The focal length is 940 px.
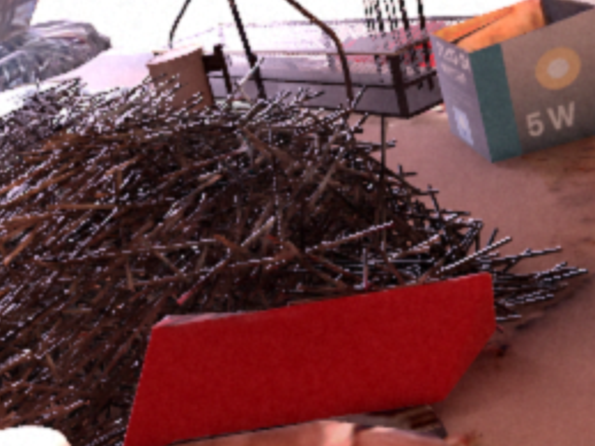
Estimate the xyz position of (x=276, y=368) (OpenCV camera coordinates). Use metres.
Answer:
(-0.013, 0.086, 0.556)

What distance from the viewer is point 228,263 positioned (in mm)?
644

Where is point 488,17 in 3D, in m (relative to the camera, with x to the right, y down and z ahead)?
(0.196, -0.214, 1.001)

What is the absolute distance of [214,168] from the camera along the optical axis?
71.1 centimetres

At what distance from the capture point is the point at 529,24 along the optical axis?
1.01 metres

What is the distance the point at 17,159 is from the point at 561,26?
1.971 ft

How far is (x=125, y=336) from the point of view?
2.013 feet

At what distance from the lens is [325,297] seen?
0.62 metres

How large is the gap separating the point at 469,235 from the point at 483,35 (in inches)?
14.83

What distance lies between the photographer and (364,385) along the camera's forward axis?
551 mm

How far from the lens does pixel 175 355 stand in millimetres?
560

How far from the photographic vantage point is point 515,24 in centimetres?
100.9

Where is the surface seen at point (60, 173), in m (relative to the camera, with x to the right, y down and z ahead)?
(-0.180, -0.038, 0.696)

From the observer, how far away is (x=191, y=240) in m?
0.67
